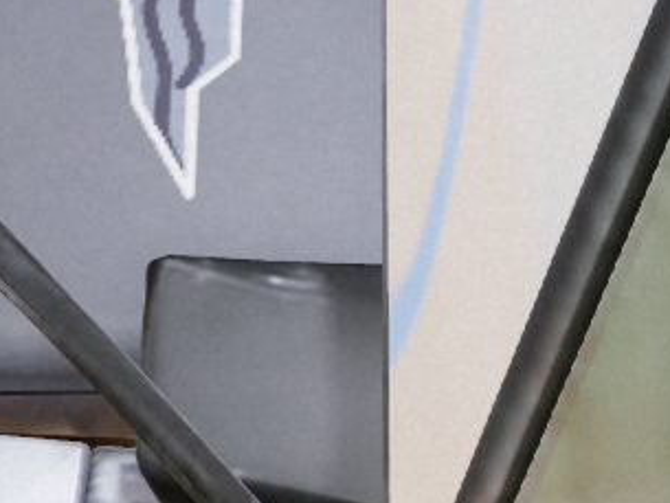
The surface at [262, 38] and the surface at [668, 392] are 364 millimeters apart.
The segment joining the surface at [633, 337] and the surface at [620, 442] has a length of 13 millimeters.
The range from the camera to the surface at [262, 38] is 832 millimeters.
The surface at [668, 392] sits 478 millimeters from the camera.
